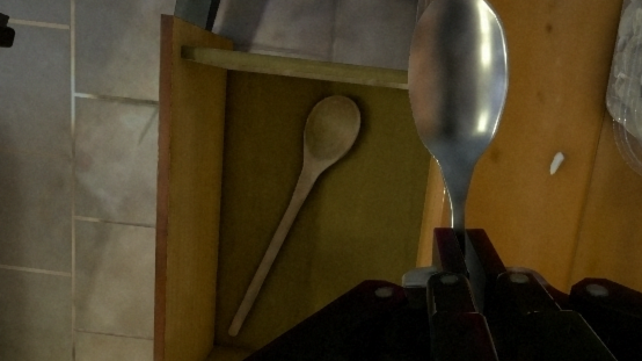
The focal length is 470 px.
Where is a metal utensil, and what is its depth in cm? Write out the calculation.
Pixel: (460, 70)
Edges: (414, 123), (499, 123)
Apparent size = 499 − 414 = 85 px
Real size ≈ 2.9 cm
Distance from the camera = focal length × real size ÷ apparent size = 470 × 2.9 ÷ 85 = 16.0 cm
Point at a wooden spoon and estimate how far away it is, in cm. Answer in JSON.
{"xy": [335, 122], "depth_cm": 50.5}
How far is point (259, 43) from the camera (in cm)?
110.2
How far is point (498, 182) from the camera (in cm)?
26.6
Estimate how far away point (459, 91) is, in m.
0.166
